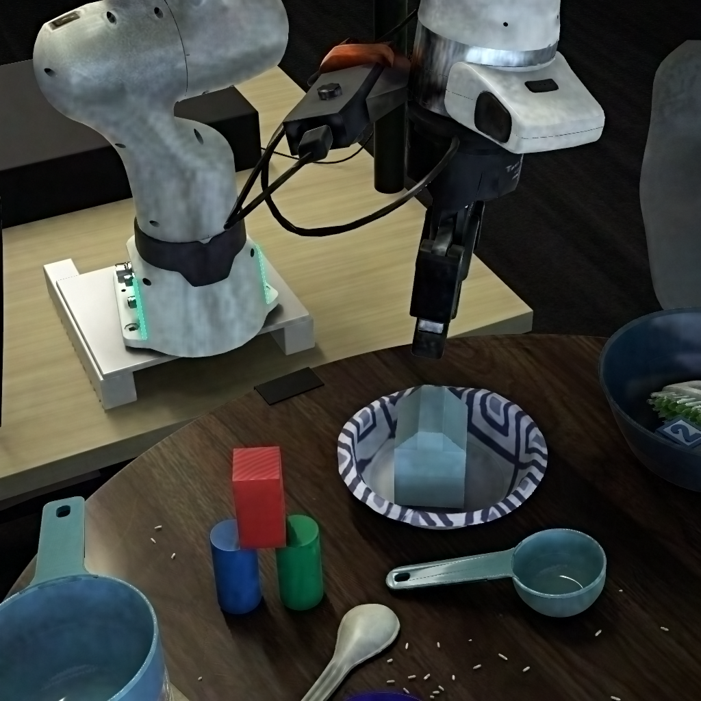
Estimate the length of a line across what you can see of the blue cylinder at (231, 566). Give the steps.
Actual size ≈ 2.9 cm
Opposite edges: (213, 569), (258, 563)
Size in pixels = √((258 − 213)² + (569 − 563)²) = 45 px
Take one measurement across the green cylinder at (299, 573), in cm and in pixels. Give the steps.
Actual size ≈ 6.6 cm
Opposite edges: (295, 514), (302, 610)
Size in pixels = √((302 − 295)² + (610 − 514)²) = 96 px
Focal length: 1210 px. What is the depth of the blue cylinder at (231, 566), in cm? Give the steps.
Distance from the camera = focal length × actual size / size in pixels = 1210 × 2.9 / 45 = 78.0 cm
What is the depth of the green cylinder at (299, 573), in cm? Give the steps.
Distance from the camera = focal length × actual size / size in pixels = 1210 × 6.6 / 96 = 83.2 cm
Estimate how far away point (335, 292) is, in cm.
153.5
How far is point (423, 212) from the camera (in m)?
1.69
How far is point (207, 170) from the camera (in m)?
1.23
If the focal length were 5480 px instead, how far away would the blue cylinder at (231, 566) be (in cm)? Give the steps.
Distance from the camera = focal length × actual size / size in pixels = 5480 × 2.9 / 45 = 353.2 cm
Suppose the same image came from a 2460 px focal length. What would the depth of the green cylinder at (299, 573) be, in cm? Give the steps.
Distance from the camera = focal length × actual size / size in pixels = 2460 × 6.6 / 96 = 169.1 cm
